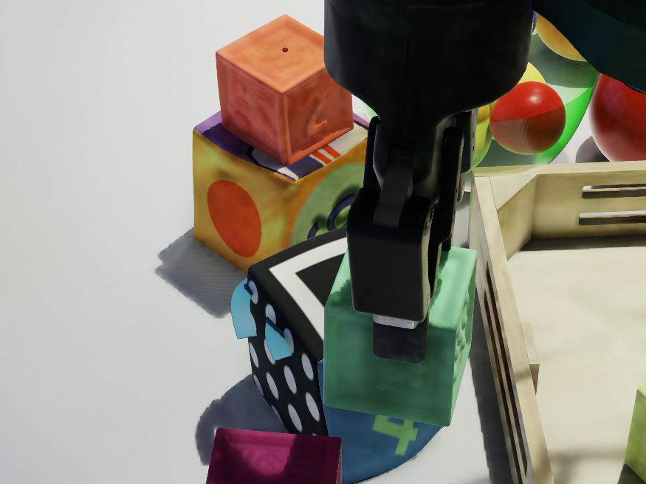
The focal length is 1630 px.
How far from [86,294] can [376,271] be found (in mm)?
374

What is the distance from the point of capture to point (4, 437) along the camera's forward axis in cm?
84.2

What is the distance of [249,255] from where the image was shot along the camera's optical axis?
0.921 meters

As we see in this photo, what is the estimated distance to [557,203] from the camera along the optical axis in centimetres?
93.2

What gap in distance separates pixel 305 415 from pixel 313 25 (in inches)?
15.64

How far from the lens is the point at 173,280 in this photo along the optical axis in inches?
36.69

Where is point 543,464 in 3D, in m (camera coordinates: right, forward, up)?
(0.102, 0.755, -0.103)

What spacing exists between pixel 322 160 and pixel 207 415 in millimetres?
153

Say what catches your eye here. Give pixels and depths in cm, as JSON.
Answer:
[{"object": "orange block", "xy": [306, 108], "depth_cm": 87.5}]

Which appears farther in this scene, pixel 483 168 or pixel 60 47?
pixel 60 47

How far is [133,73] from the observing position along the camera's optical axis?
108.8 cm

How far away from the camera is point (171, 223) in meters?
0.970

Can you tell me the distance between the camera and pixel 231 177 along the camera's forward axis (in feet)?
2.946

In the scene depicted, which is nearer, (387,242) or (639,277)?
(387,242)

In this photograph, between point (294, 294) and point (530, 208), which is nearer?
point (294, 294)

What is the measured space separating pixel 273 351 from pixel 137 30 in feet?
1.336

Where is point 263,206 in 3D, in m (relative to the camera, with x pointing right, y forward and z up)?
(-0.032, 0.891, 0.020)

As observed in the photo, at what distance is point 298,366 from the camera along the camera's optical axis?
0.794 meters
